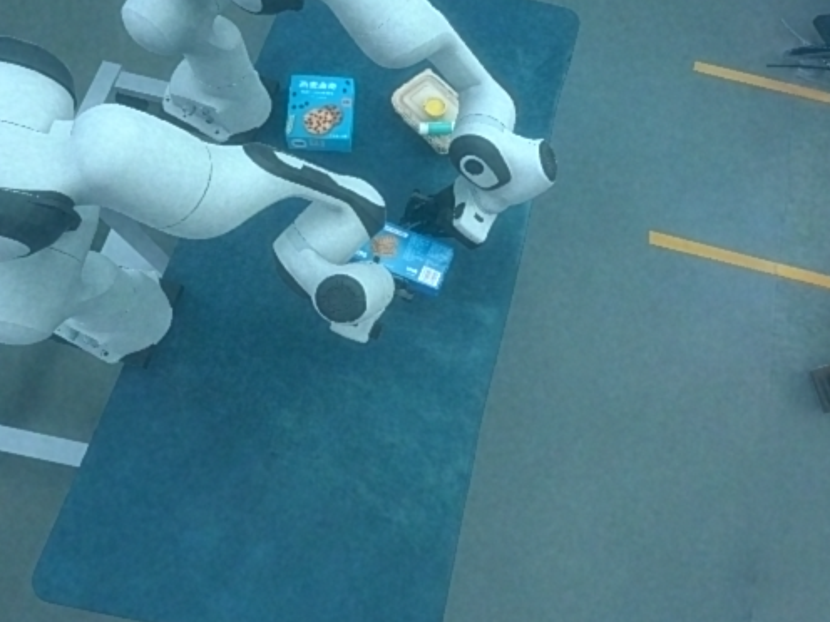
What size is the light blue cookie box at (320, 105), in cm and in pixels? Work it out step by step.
Physical span ≈ 16.4 cm
Edges: (318, 150), (322, 77)
Apparent span = √((322 - 318)² + (150 - 77)²) = 73 px
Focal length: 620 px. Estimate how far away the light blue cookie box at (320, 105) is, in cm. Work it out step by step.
Distance = focal length × physical span / apparent span = 620 × 16.4 / 73 = 139.3 cm
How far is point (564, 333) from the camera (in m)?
2.043
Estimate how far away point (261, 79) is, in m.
1.377
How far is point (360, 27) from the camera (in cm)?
80.2
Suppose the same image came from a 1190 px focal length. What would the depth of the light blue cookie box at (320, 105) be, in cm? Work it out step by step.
Distance = focal length × physical span / apparent span = 1190 × 16.4 / 73 = 267.3 cm
